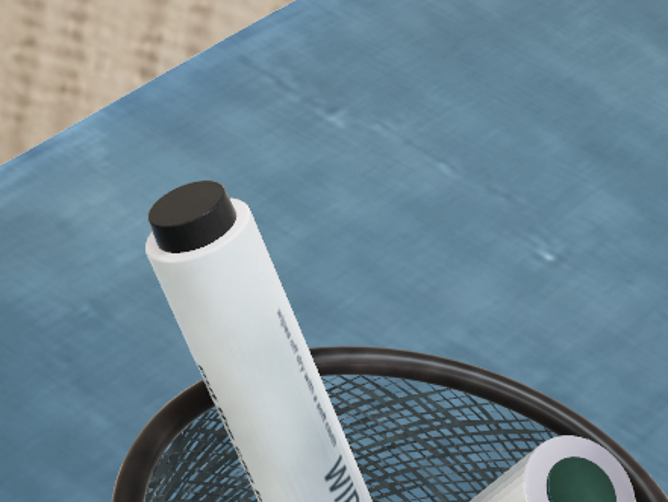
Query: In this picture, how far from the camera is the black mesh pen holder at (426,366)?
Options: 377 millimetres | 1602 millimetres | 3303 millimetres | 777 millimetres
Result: 377 millimetres
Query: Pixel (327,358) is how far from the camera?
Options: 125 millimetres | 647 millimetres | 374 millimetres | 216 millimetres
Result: 374 millimetres
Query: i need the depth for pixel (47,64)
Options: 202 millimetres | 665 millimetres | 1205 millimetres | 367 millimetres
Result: 1205 millimetres
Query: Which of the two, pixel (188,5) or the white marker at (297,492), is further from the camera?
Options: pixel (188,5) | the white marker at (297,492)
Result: pixel (188,5)
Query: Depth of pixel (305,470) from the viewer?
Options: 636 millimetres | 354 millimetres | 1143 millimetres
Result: 354 millimetres
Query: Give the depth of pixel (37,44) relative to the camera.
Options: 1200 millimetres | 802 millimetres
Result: 1200 millimetres
